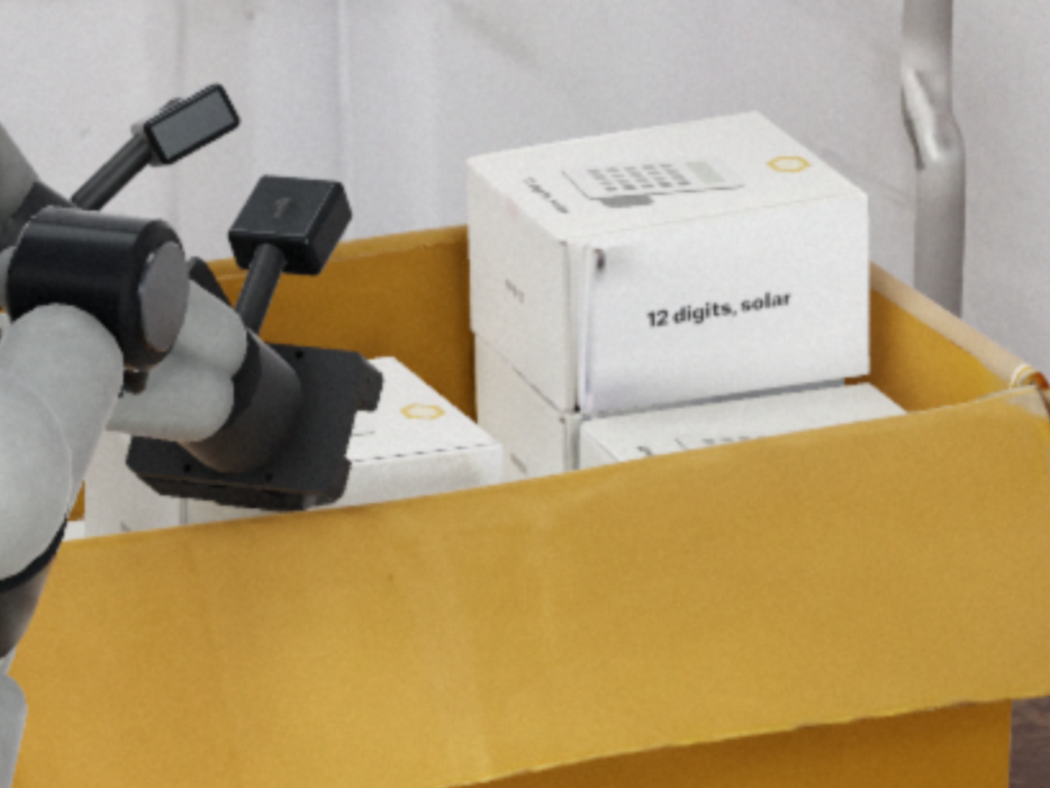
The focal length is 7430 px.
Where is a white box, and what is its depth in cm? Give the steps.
Position in the image: (673, 245)
Endpoints: (470, 290), (867, 235)
Size in pixels = sqrt((867 - 470)^2 + (290 - 235)^2) = 401 px
Actual size ≈ 19.6 cm
Distance from the camera = focal length * actual size / size in pixels = 7430 * 19.6 / 401 = 363.2 cm
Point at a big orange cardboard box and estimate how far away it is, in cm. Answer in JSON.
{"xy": [301, 689], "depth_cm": 322.9}
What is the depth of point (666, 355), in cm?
345.0
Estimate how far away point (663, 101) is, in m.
4.209
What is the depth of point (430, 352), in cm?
356.0
